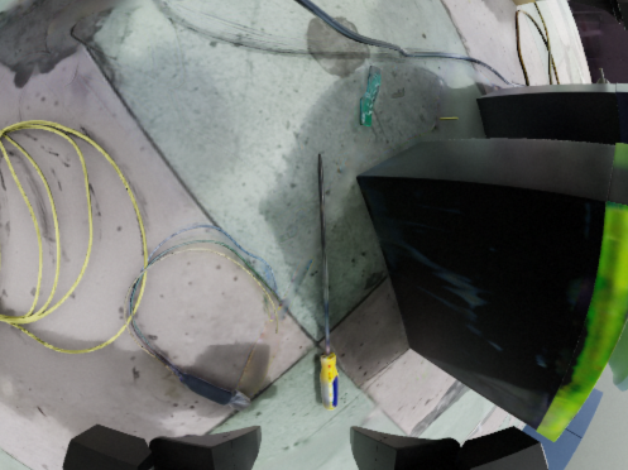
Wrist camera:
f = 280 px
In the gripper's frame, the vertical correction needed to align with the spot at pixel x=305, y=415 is 24 mm down.
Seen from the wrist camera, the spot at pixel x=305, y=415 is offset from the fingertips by 1 mm left.
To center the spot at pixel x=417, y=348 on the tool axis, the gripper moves 105 mm right and 31 mm up.
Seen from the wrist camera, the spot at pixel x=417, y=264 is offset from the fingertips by 74 mm right.
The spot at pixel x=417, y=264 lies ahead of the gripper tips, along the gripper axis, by 15 mm.
